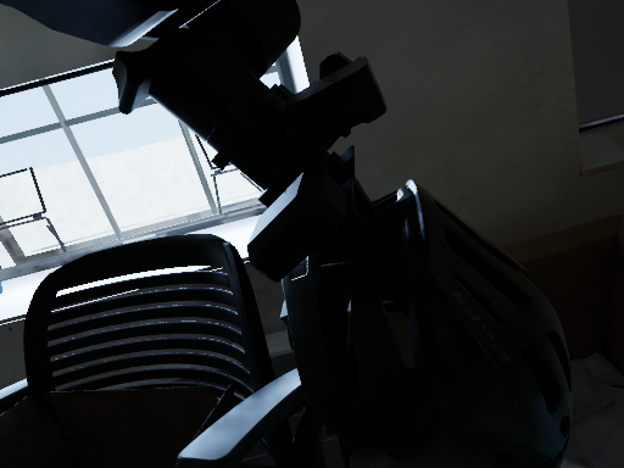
If I'm looking through this camera, how far away is the black office chair at (227,438)? Give it in inches.
=> around 13.8 inches
The spot at (329,102) from the bicycle helmet at (494,383), distance? Give it in inches.
=> around 7.9 inches
Give the depth of the spot at (284,39) relative to the camera. Give it in inches.
=> around 12.0 inches
Find the distance between the spot at (329,102) and the camera. Give it in inches.
=> around 9.7 inches
Let me know the depth of the spot at (7,389). Give it in inches.
=> around 26.8 inches
